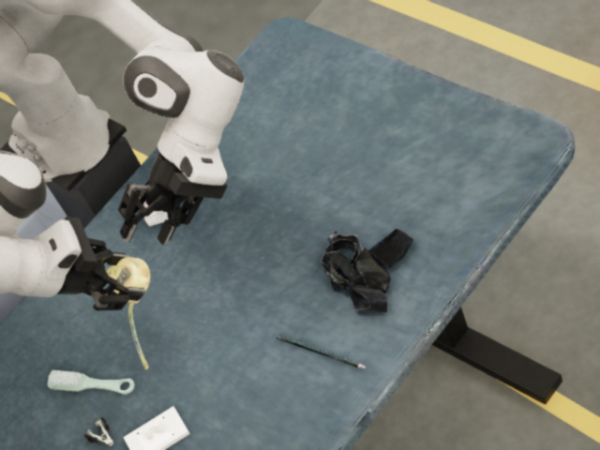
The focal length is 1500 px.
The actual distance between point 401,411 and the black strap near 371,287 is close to 82 cm.
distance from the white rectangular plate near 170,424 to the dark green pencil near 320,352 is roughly 28 cm
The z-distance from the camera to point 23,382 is 264 cm.
